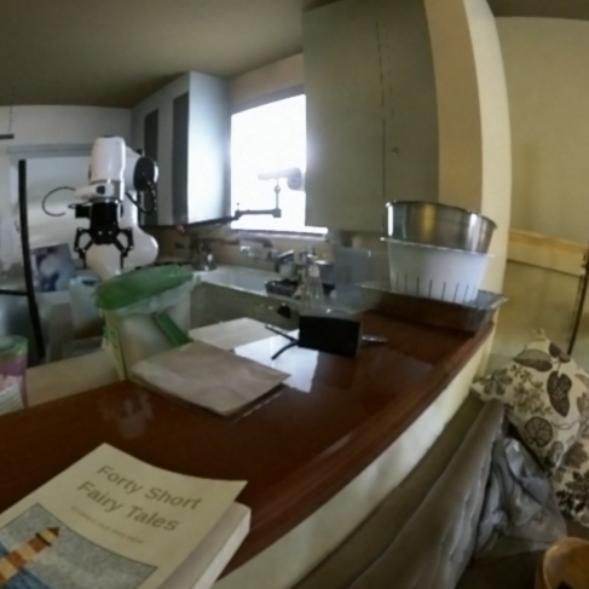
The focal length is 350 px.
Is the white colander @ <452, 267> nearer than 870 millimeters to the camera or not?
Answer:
yes
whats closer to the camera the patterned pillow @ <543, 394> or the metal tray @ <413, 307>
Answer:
the metal tray
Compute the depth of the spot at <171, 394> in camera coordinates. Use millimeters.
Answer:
336 millimeters
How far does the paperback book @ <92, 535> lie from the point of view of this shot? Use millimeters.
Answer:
128 millimeters
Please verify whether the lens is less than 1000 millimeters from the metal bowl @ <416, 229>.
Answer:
yes
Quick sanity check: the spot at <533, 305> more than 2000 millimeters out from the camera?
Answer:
no
